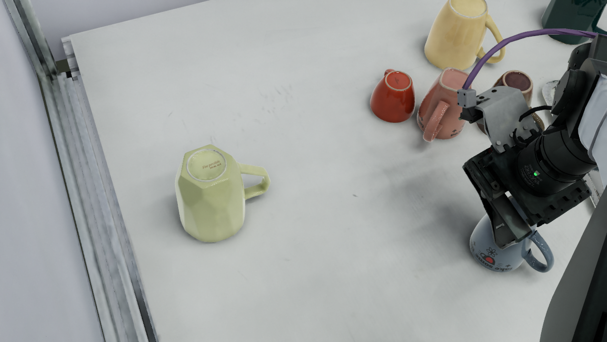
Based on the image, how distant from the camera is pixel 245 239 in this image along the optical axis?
0.807 m

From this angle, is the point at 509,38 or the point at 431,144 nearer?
the point at 509,38

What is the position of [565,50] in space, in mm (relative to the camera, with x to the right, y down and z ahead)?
(419, -193, 1018)

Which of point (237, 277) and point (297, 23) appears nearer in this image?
point (237, 277)

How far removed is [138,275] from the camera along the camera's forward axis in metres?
0.792

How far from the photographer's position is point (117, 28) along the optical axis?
1.004 m

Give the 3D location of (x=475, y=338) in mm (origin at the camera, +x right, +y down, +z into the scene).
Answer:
(201, 196, 747)

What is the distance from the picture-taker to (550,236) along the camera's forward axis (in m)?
0.827

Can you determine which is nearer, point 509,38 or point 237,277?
point 509,38

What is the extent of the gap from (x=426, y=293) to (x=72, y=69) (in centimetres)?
63.0

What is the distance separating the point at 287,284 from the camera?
2.543 ft

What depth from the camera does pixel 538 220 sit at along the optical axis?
66.4 centimetres

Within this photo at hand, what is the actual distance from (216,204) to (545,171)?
356 millimetres

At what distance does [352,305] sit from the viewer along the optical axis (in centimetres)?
76.3

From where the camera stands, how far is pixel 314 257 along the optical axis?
0.797 meters

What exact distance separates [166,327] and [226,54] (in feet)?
1.434

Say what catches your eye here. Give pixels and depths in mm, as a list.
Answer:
- small red cup [388,105]: 898 mm
- light green mug [206,194]: 720 mm

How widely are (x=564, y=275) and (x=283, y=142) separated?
1.820 feet
